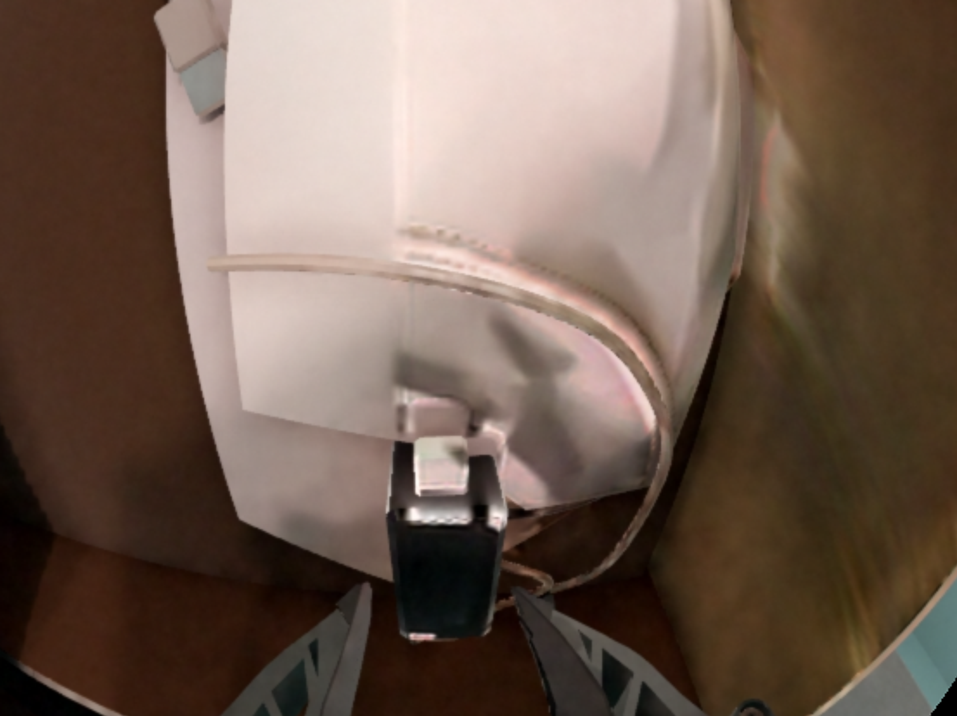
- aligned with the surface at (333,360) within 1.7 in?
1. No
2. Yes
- 1
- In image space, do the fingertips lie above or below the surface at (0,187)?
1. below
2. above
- 1
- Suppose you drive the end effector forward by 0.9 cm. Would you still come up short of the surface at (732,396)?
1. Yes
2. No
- 1
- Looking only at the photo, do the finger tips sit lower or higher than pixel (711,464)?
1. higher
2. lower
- 2
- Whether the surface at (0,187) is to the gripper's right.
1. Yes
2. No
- 2
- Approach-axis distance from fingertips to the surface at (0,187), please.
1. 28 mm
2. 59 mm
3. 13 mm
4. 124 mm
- 1
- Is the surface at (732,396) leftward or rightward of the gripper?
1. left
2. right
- 2
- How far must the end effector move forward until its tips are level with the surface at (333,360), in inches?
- 0.2 in
